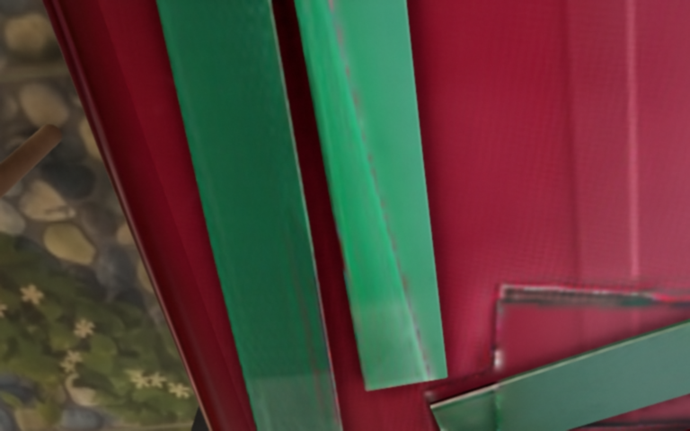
Does the camera see the green strip at pixel 230,112 at a greater distance than the spot at pixel 587,370?
Answer: no
The spot at pixel 620,368 — depth? Report lengths in mm.
Answer: 135 millimeters
What distance is the spot at pixel 308,382 from the camera at? Report lengths in mm.
Answer: 139 millimeters
